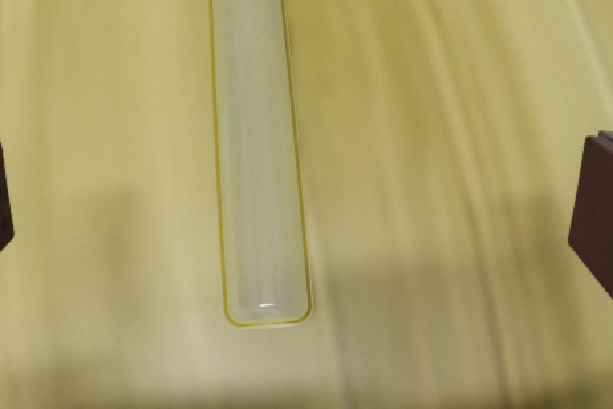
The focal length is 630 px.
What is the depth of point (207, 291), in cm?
14.6
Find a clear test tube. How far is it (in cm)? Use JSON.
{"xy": [259, 275], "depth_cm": 12.6}
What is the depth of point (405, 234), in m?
0.146
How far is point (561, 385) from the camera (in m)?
0.136
